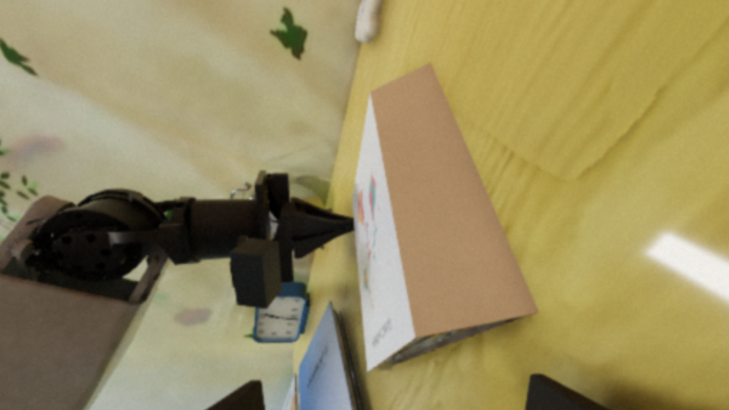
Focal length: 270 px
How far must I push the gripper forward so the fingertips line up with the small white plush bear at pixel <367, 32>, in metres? 0.292 m
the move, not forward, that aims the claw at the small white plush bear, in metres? 0.019 m left, 0.211 m up
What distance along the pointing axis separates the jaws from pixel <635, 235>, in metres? 0.009 m
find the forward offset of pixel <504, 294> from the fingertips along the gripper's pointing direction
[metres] 0.033 m
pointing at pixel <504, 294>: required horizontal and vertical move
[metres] 0.045 m right, 0.015 m up
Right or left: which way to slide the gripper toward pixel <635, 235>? right
